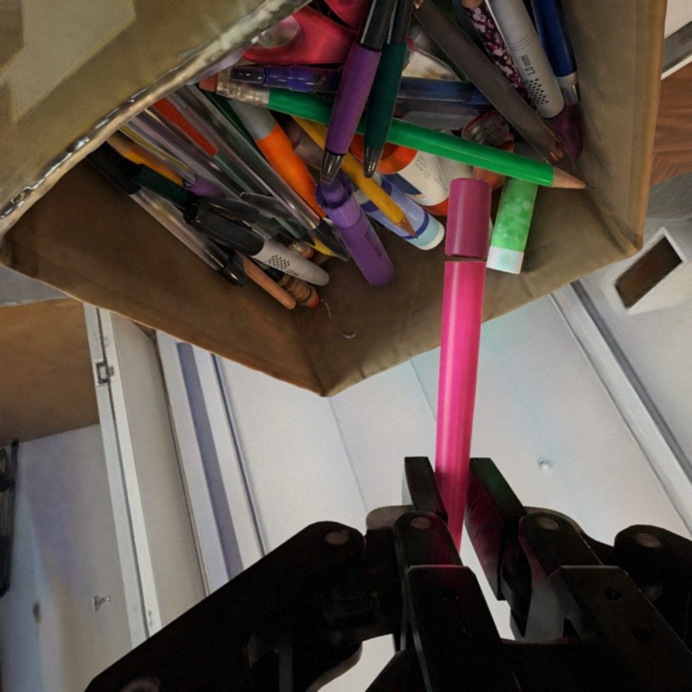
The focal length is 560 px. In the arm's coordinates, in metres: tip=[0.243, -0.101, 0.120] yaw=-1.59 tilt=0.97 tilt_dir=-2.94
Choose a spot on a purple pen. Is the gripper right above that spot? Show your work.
Purple pen: pixel (349, 93)
Spot straight below the gripper: (306, 120)
Error right in the image ≈ 0.012 m
Error up in the image ≈ 0.026 m
Image right, in the arm's axes = (cos(yaw), sin(yaw)) = (cos(-1.59), sin(-1.59)) = (-0.019, -1.000)
Image up, in the arm's axes = (-sin(yaw), cos(yaw)) = (1.000, -0.019)
Move = error right * image right + error up * image up = 0.012 * (-0.019, -1.000) + 0.026 * (1.000, -0.019) = (0.026, -0.012) m
New position = tip + move = (0.243, -0.101) + (0.026, -0.012) = (0.269, -0.113) m
Distance to move = sqrt(0.026^2 + (-0.012)^2) = 0.029 m
Lined up (within 0.02 m)? 0.029 >= 0.02, so no
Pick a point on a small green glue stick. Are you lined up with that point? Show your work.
Small green glue stick: pixel (524, 196)
Spot straight below the gripper: (306, 120)
Error right in the image ≈ 0.117 m
Error up in the image ≈ -0.075 m
Image right, in the arm's axes = (cos(yaw), sin(yaw)) = (cos(-1.59), sin(-1.59)) = (-0.019, -1.000)
Image up, in the arm's axes = (-sin(yaw), cos(yaw)) = (1.000, -0.019)
Move = error right * image right + error up * image up = 0.117 * (-0.019, -1.000) + (-0.075) * (1.000, -0.019) = (-0.077, -0.116) m
New position = tip + move = (0.243, -0.101) + (-0.077, -0.116) = (0.166, -0.217) m
Distance to move = sqrt((-0.077)^2 + (-0.116)^2) = 0.139 m
Lined up (within 0.02 m)? 0.139 >= 0.02, so no
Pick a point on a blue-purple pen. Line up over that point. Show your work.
Blue-purple pen: pixel (304, 84)
Spot straight below the gripper: (306, 120)
Error right in the image ≈ -0.003 m
Error up in the image ≈ 0.027 m
Image right, in the arm's axes = (cos(yaw), sin(yaw)) = (cos(-1.59), sin(-1.59)) = (-0.019, -1.000)
Image up, in the arm's axes = (-sin(yaw), cos(yaw)) = (1.000, -0.019)
Move = error right * image right + error up * image up = -0.003 * (-0.019, -1.000) + 0.027 * (1.000, -0.019) = (0.027, 0.002) m
New position = tip + move = (0.243, -0.101) + (0.027, 0.002) = (0.270, -0.099) m
Distance to move = sqrt(0.027^2 + 0.002^2) = 0.027 m
Lined up already (within 0.02 m)? 0.027 >= 0.02, so no
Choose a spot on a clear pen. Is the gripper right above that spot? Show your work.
Clear pen: pixel (272, 178)
Spot straight below the gripper: (306, 120)
Error right in the image ≈ -0.020 m
Error up in the image ≈ -0.016 m
Image right, in the arm's axes = (cos(yaw), sin(yaw)) = (cos(-1.59), sin(-1.59)) = (-0.019, -1.000)
Image up, in the arm's axes = (-sin(yaw), cos(yaw)) = (1.000, -0.019)
Move = error right * image right + error up * image up = -0.020 * (-0.019, -1.000) + (-0.016) * (1.000, -0.019) = (-0.016, 0.020) m
New position = tip + move = (0.243, -0.101) + (-0.016, 0.020) = (0.227, -0.081) m
Distance to move = sqrt((-0.016)^2 + 0.020^2) = 0.026 m
Lined up (within 0.02 m)? 0.026 >= 0.02, so no
